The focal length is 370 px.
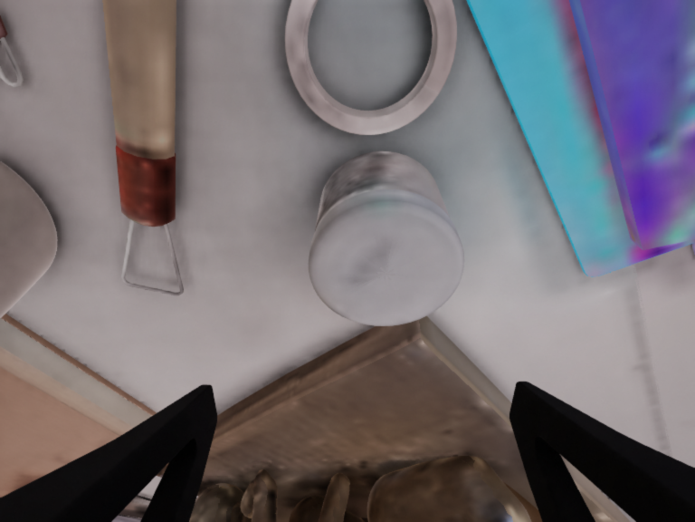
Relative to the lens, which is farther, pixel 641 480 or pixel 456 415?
pixel 456 415

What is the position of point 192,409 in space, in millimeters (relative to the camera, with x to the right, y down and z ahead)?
(-40, 38, 96)

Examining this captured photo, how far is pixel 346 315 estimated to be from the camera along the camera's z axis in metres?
0.157

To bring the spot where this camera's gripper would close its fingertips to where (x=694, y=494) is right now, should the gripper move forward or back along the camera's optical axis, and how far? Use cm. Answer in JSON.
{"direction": "back", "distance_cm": 5.4}

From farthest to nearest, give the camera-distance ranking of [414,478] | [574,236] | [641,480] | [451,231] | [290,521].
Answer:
[290,521] → [414,478] → [574,236] → [451,231] → [641,480]

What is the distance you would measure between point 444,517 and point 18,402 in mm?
336

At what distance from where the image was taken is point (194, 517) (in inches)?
11.51

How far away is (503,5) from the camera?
0.134 metres

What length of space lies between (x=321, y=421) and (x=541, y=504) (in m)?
0.185

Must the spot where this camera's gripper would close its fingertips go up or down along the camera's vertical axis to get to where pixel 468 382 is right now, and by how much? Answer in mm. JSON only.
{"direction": "down", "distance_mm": 34}

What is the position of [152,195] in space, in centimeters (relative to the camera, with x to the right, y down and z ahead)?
(-8.8, -3.0, 16.7)

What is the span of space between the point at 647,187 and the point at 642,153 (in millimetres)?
17

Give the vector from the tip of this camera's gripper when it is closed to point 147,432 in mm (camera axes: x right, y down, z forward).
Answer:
(-47, -5, -31)

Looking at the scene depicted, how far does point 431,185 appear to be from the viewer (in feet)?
0.507

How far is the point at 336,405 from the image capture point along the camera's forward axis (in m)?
0.246

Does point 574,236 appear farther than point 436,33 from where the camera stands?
Yes

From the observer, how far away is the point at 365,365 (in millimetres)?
221

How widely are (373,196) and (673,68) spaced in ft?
0.394

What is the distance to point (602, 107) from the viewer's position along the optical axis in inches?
5.87

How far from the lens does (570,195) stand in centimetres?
17.7

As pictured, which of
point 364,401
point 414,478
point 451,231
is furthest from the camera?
point 414,478

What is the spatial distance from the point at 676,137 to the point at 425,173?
10.0 cm

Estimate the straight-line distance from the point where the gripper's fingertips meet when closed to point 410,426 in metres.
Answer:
0.170

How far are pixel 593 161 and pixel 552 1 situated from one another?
70mm

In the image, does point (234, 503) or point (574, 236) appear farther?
point (234, 503)

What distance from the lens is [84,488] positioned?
0.199ft

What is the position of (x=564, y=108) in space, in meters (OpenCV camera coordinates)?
(0.090, -0.064, 0.154)
